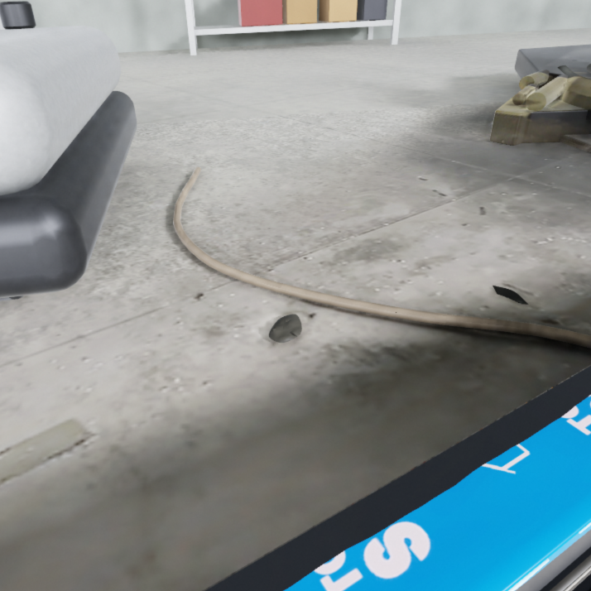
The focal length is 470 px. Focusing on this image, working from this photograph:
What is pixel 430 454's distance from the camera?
0.826ft

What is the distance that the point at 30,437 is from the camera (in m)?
0.26

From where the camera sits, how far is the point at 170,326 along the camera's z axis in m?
0.34

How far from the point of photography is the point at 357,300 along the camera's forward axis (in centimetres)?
35.8

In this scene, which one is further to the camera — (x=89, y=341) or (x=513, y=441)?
(x=89, y=341)

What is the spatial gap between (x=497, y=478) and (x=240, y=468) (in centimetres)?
12.6

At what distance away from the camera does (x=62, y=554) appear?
0.20 m

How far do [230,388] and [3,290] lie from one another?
0.535 feet

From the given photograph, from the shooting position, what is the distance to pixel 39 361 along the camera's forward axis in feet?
1.01

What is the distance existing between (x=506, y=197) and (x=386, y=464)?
16.46 inches

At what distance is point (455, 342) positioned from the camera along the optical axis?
0.33 meters

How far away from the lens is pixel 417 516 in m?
0.15

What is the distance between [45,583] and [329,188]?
0.49 m

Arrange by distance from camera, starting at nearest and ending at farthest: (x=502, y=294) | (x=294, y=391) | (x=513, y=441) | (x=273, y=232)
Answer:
(x=513, y=441)
(x=294, y=391)
(x=502, y=294)
(x=273, y=232)

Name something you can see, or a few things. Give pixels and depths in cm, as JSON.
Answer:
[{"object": "beige cord", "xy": [463, 319], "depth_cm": 33.9}]

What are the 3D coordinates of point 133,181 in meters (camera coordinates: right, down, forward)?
(-0.223, -0.157, 0.624)

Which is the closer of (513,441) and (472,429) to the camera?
(513,441)

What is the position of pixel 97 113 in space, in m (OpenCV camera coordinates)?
(-0.226, -0.207, 0.510)
